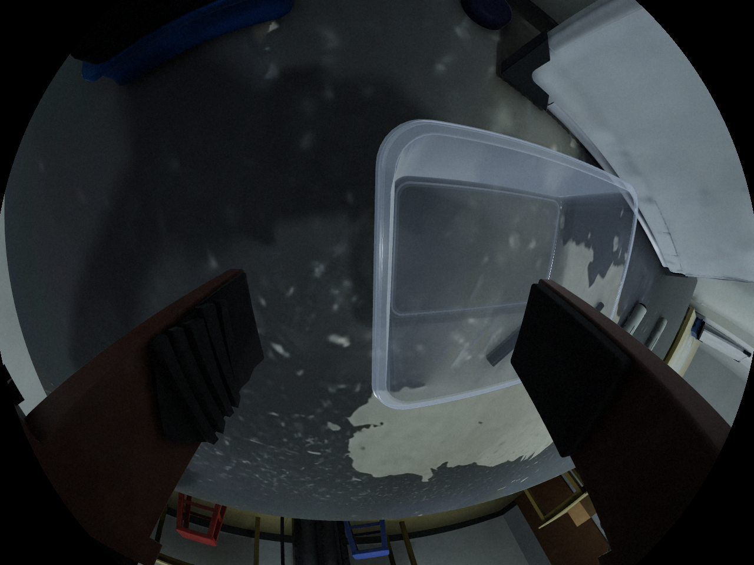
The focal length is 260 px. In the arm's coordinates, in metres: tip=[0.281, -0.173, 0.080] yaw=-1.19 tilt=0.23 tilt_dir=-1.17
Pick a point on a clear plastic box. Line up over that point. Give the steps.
Clear plastic box: pixel (449, 328)
Where the gripper would land: (373, 286)
Error right in the picture ≈ 0.054 m
Error up in the picture ≈ -0.046 m
Picture right, in the arm's axes = (cos(yaw), sin(yaw)) = (cos(-1.19), sin(-1.19)) = (0.372, -0.928)
Picture up, in the arm's axes = (-sin(yaw), cos(yaw)) = (0.928, 0.372)
Move = error right · picture right + error up · picture up = 0.054 · (0.372, -0.928) + (-0.046) · (0.928, 0.372) = (-0.023, -0.067) m
Goal = tip + move = (0.281, -0.173) + (-0.023, -0.067) = (0.258, -0.240) m
Distance to move = √((-0.023)² + (-0.067)²) = 0.071 m
Lined up before moving (within 0.02 m)? 0.071 ≥ 0.02, so no
